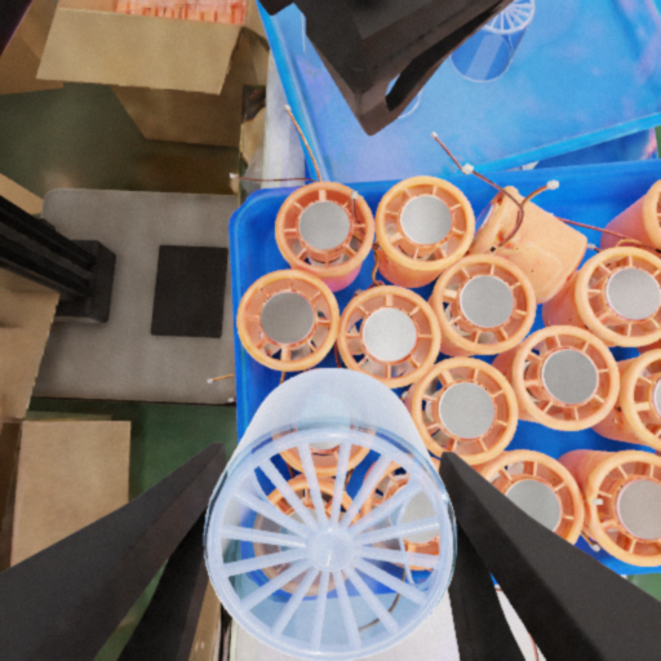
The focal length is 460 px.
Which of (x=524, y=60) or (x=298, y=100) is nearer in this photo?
(x=298, y=100)

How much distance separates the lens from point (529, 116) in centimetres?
41.0

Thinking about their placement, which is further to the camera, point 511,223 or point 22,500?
point 22,500

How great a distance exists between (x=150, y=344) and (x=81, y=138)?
70.2 centimetres

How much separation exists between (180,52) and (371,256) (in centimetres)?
74.5

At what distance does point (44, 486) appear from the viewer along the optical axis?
0.821 m

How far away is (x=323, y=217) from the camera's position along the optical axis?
0.262 m

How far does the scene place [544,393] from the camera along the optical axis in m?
0.247

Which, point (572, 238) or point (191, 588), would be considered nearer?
point (191, 588)

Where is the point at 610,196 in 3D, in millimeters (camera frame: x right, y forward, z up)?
(193, 319, 92)

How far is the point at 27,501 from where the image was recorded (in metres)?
0.805

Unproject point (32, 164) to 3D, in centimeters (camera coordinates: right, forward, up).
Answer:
(-81.4, 126.4, 45.4)

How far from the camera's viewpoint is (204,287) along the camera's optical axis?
0.993m

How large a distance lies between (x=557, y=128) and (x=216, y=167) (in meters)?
1.035

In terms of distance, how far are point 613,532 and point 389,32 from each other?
11.81 inches

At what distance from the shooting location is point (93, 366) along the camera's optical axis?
971mm

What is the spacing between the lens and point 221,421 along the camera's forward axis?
1.158 meters
